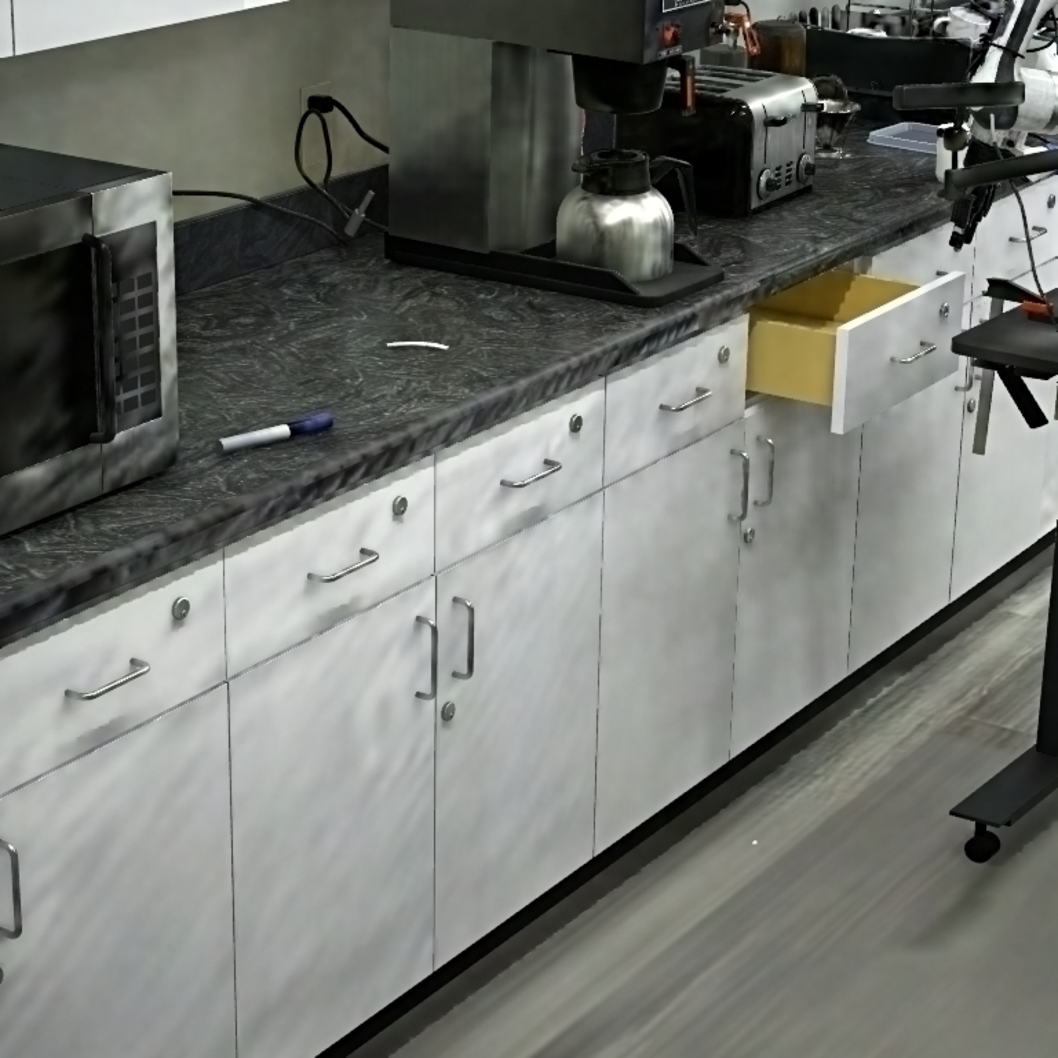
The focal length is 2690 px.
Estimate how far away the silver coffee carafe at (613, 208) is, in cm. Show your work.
Real size ≈ 20.7 cm
Opposite edges: (566, 195), (698, 233)
Size in the image = sqrt((698 - 566)^2 + (233 - 195)^2) = 137 px
Distance = focal length * real size / size in the image = 2690 * 20.7 / 137 = 406.4 cm
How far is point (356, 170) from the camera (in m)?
4.034
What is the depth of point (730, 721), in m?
4.110
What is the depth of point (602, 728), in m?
3.764
